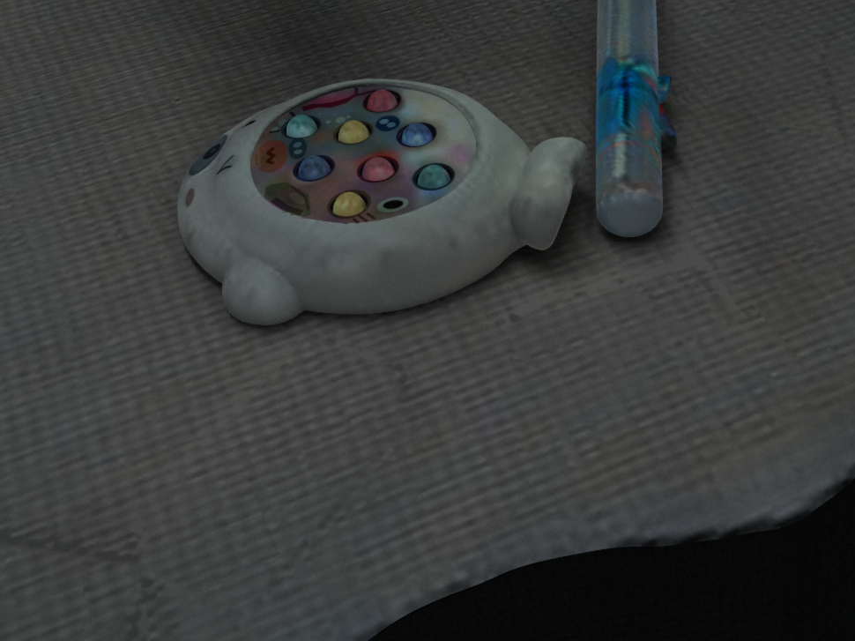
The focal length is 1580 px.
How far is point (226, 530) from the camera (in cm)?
82.1
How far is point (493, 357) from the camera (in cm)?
90.8
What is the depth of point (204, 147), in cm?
107.5
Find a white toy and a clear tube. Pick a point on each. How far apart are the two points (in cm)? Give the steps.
White toy: at (285, 244), depth ~ 92.9 cm
Clear tube: at (633, 190), depth ~ 95.5 cm
Gap across the image ~ 20.9 cm
Depth gap = 95.5 - 92.9 = 2.6 cm
Distance = sqrt(gap across the image**2 + depth gap**2) = sqrt(20.9**2 + 2.6**2) = 21.1 cm
